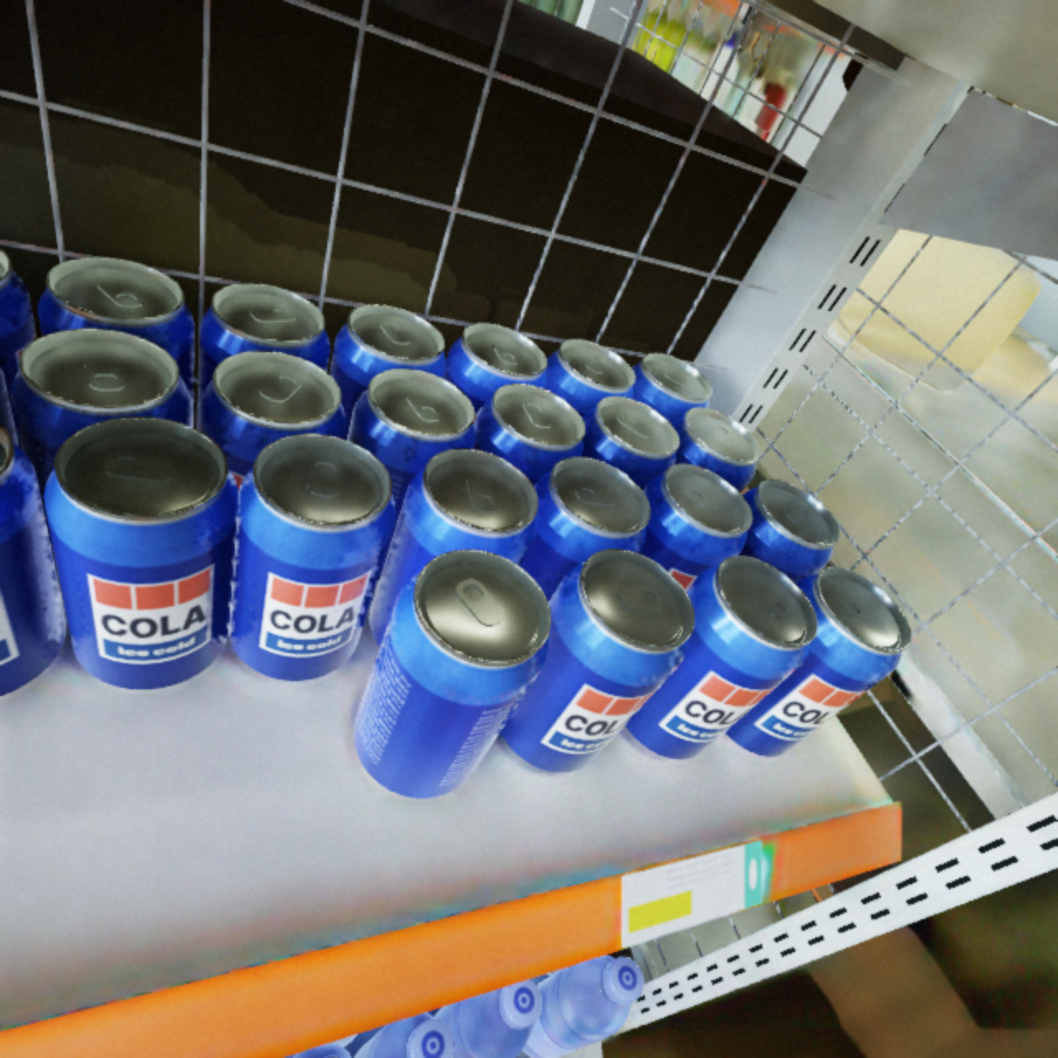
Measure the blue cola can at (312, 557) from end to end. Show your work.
Actual size ≈ 11.7 cm
Edge pixels: (304, 680), (321, 434)
Size in the image = √((321 − 304)² + (680 − 434)²) = 247 px
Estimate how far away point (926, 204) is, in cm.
38.0
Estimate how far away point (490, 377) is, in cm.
37.3
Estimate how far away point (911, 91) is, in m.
0.379
